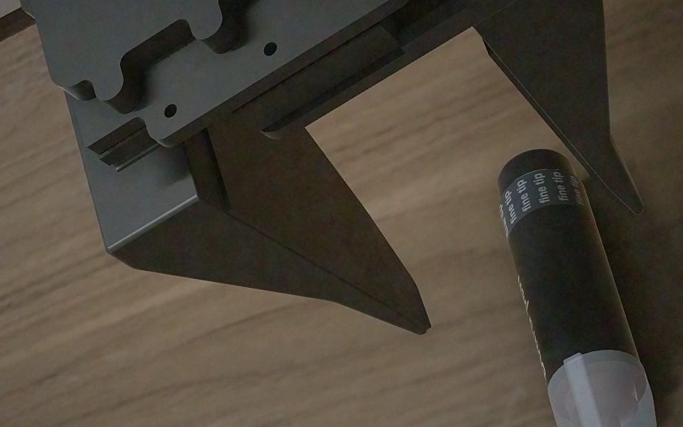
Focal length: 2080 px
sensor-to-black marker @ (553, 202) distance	44 cm
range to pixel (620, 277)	45 cm
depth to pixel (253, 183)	38 cm
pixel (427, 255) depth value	48 cm
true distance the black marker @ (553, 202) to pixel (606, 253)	2 cm
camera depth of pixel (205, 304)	51 cm
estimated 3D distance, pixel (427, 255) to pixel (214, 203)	13 cm
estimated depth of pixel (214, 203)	36 cm
